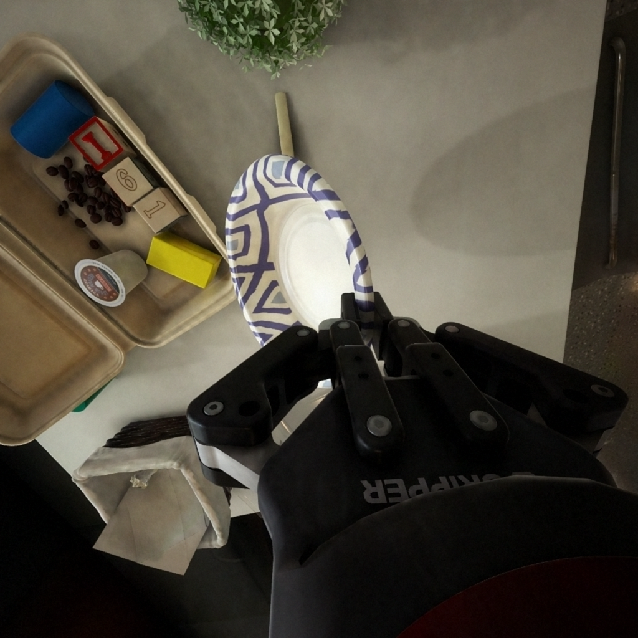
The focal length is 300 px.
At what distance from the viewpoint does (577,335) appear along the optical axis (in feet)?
4.094

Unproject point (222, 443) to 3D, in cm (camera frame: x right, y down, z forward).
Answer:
(-2.6, 3.4, 8.1)

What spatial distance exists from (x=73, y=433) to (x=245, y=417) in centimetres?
52.0

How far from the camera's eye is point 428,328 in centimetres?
37.8

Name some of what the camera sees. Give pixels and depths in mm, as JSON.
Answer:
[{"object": "yellow block", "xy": [201, 265], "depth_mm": 298}, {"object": "blue cylinder", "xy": [45, 122], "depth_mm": 246}, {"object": "green plant", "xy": [254, 30], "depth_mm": 181}, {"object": "small cup", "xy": [96, 282], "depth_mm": 288}, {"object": "lined basket", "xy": [153, 435], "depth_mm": 395}, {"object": "wooden cube", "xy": [134, 176], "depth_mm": 264}]

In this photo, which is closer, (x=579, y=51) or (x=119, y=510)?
(x=579, y=51)

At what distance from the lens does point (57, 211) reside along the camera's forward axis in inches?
11.85

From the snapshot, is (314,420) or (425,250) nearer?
(314,420)

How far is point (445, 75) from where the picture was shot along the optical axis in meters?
0.265

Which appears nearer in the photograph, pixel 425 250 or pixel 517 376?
pixel 517 376

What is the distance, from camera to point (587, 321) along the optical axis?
122.0 cm

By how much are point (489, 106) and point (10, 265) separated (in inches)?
19.11

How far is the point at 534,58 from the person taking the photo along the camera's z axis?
0.856 feet

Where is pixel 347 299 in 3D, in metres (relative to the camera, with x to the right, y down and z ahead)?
(0.014, -0.010, 0.153)

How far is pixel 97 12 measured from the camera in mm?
241

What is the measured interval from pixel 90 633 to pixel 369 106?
1.589 metres

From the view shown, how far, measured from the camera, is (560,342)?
0.392m

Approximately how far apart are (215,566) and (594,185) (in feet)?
5.144
